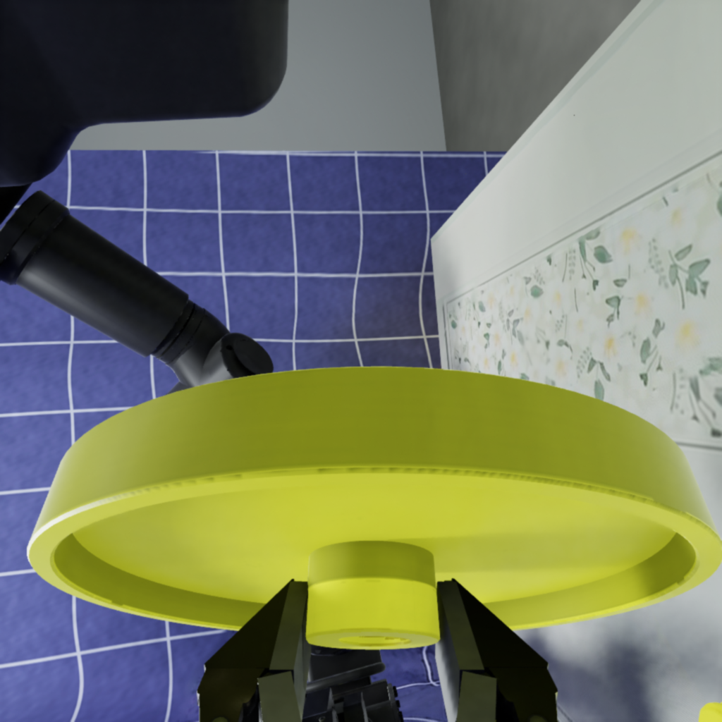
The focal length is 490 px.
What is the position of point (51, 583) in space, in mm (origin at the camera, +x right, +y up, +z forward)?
(-91, -65, 144)

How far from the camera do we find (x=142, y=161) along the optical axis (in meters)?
0.756

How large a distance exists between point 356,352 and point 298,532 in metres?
0.608

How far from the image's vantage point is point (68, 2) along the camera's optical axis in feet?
0.742

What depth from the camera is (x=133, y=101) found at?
0.296 m

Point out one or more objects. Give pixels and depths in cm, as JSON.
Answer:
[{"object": "yellow round plate", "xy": [563, 511], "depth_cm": 12.6}]

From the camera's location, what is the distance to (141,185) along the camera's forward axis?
75.0cm

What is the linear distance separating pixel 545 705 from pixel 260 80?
332mm

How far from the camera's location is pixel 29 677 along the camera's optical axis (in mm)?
610

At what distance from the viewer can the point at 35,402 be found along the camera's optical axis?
671 mm

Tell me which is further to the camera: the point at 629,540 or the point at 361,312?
the point at 361,312

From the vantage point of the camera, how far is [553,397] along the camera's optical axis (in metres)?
0.094

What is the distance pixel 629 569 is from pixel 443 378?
132 mm

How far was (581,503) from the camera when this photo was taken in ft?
0.397

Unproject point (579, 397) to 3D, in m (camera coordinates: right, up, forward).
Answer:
(0.043, -0.007, 0.097)

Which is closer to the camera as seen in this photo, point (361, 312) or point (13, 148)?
point (13, 148)

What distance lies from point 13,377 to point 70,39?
0.568 metres

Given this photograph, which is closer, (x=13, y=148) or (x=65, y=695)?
(x=13, y=148)
